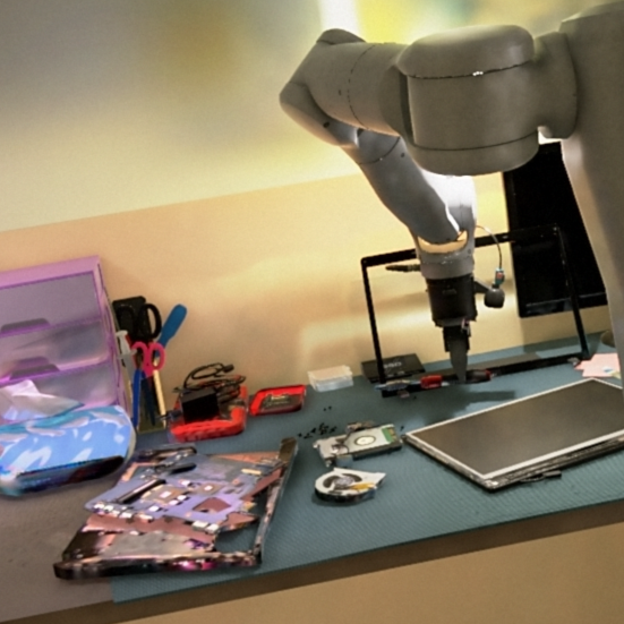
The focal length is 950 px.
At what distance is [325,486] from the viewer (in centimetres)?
116.9

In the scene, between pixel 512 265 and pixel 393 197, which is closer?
pixel 393 197

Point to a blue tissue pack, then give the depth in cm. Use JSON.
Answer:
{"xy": [39, 451], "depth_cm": 127.6}

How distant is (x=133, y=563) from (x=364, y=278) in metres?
0.623

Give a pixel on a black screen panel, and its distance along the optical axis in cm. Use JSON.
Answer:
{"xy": [526, 430], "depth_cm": 125.7}

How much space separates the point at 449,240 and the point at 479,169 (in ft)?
1.652

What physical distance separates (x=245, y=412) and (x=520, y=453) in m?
0.465

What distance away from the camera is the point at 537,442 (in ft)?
3.990

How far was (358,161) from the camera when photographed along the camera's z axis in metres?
1.206

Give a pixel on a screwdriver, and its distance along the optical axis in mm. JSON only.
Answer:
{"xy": [481, 377], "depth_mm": 1402}

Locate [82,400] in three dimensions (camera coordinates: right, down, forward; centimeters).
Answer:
(-34.1, 13.1, 139.8)

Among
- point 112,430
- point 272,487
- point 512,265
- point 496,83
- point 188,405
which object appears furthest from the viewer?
point 512,265

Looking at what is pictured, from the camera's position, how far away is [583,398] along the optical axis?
134.2cm

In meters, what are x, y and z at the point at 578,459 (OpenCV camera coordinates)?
(0.319, 0.177, 1.163)

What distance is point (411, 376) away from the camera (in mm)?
1569

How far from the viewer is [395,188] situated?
4.051 feet

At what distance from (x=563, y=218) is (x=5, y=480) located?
3.075 feet

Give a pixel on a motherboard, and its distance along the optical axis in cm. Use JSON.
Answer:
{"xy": [162, 490], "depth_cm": 118.1}

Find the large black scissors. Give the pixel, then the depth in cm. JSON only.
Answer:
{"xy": [138, 322], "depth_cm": 152.4}

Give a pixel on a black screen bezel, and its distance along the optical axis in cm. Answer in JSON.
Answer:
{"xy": [535, 365], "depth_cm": 151.4}

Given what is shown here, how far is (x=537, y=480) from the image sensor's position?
112.1cm

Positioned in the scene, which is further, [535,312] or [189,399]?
[535,312]

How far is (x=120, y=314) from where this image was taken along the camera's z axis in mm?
1523
